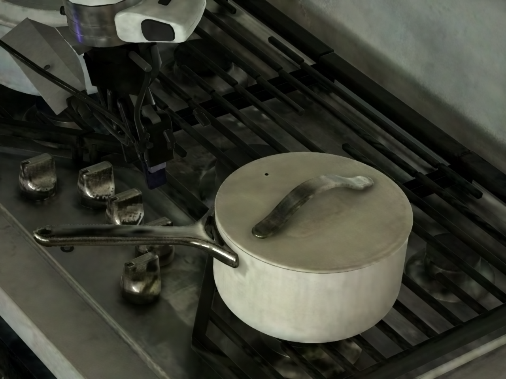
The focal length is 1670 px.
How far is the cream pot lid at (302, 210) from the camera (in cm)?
170.4
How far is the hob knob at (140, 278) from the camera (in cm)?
180.6
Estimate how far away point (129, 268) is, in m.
1.788
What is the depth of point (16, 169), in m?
1.997
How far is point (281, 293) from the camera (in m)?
1.655
